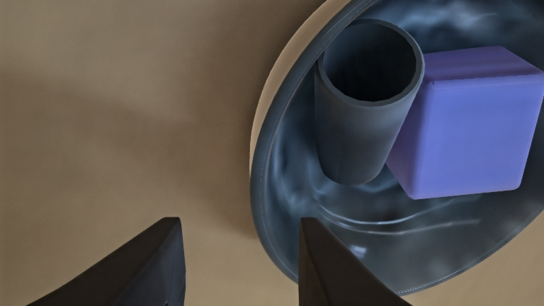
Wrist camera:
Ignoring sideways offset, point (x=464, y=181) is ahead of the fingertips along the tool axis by 33 mm.
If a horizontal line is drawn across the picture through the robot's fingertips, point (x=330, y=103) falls above it.
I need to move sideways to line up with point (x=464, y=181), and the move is 50 mm right.
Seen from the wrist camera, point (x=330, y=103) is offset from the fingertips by 16 mm right.
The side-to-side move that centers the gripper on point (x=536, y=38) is 69 mm right.
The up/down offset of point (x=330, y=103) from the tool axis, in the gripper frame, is 20 mm up.
